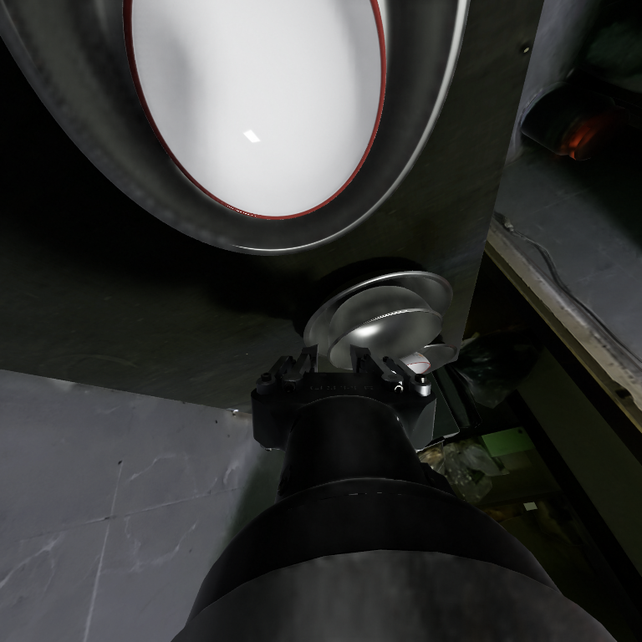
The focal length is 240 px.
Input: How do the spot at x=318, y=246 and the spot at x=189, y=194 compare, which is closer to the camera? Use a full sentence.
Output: The spot at x=318, y=246 and the spot at x=189, y=194 differ in depth, and the closer of them is the spot at x=189, y=194.
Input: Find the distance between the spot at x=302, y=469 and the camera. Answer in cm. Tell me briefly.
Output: The spot at x=302, y=469 sits 6.4 cm from the camera.
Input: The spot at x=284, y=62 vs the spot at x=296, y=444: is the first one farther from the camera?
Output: Yes
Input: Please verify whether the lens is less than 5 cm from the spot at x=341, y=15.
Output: No
